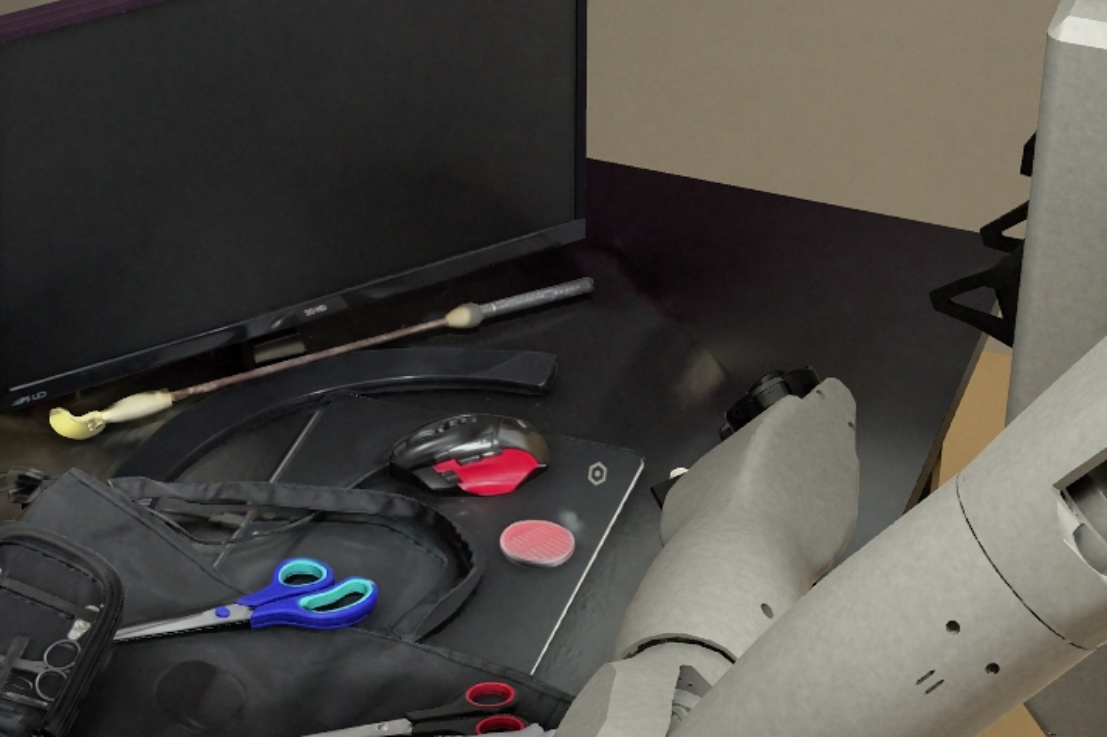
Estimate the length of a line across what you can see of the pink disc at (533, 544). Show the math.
Real size: about 5.4 cm
Edge pixels: (500, 544), (574, 544)
Apparent size = 574 - 500 = 74 px
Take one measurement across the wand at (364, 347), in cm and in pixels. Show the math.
Real size: about 46.1 cm
Edge pixels: (52, 428), (592, 289)
Apparent size = sqrt((592 - 52)^2 + (428 - 289)^2) = 558 px
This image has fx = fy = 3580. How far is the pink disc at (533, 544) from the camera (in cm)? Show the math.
Depth = focal length * real size / apparent size = 3580 * 5.4 / 74 = 261.2 cm
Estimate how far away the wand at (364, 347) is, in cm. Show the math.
Depth = focal length * real size / apparent size = 3580 * 46.1 / 558 = 295.8 cm
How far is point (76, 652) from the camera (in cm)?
238.8
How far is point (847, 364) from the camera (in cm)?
282.8
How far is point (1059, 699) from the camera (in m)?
2.087
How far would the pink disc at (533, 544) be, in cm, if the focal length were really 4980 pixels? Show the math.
Depth = focal length * real size / apparent size = 4980 * 5.4 / 74 = 363.4 cm
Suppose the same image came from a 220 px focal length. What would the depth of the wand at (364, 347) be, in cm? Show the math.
Depth = focal length * real size / apparent size = 220 * 46.1 / 558 = 18.2 cm
